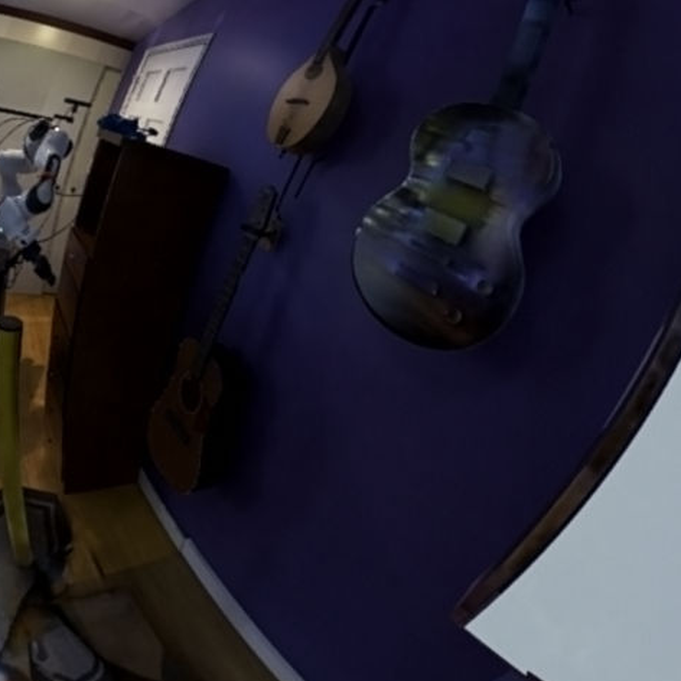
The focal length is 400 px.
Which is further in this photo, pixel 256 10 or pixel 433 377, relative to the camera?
pixel 256 10

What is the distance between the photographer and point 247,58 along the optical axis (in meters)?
1.263

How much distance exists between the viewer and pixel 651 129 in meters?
0.527

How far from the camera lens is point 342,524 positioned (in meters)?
0.967

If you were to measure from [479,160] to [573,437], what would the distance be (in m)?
0.522

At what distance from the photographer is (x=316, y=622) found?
1020 mm

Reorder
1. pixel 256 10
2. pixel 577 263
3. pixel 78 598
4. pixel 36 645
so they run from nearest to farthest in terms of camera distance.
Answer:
pixel 577 263
pixel 36 645
pixel 78 598
pixel 256 10

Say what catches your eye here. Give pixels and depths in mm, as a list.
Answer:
- brown acoustic guitar (188, 409): 1135 mm
- wooden cabinet (150, 220): 1144 mm
- yellow post (5, 407): 751 mm

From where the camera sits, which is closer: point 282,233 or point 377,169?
point 377,169

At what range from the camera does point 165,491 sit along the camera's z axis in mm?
1560

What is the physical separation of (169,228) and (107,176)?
0.398 m

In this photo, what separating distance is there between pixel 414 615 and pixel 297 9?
194.1cm

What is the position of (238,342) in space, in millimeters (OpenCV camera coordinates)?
(-317, 6, 1222)

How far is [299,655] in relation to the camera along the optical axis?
106.7 centimetres

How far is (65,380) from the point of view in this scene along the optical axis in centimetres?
119.5

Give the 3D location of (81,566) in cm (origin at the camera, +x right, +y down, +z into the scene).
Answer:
(-99.5, 87.5, 114.5)

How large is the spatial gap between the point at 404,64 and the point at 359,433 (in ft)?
3.112

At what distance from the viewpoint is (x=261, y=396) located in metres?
1.154
